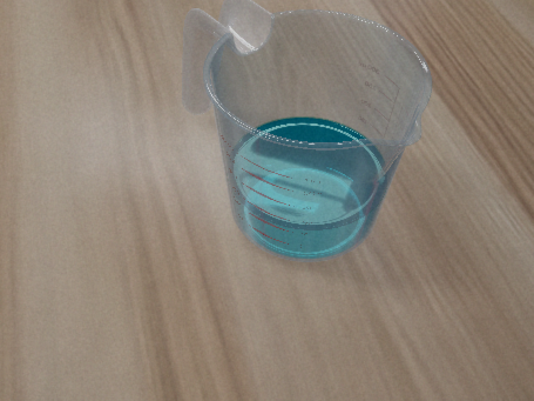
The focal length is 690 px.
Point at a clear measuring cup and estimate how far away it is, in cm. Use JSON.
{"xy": [357, 95], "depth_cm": 33.6}
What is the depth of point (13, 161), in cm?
37.6
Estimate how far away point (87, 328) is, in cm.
30.1
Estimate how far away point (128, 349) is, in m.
0.293
